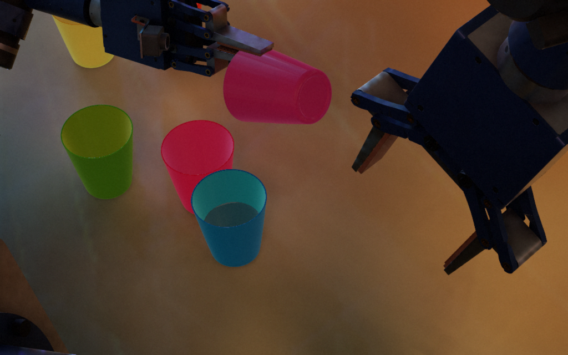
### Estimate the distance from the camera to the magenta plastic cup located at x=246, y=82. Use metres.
1.37 metres.

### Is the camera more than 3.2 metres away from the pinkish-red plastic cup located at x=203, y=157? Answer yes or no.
No.

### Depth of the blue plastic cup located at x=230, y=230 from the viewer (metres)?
1.44 metres.

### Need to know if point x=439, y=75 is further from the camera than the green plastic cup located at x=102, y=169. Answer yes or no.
No.

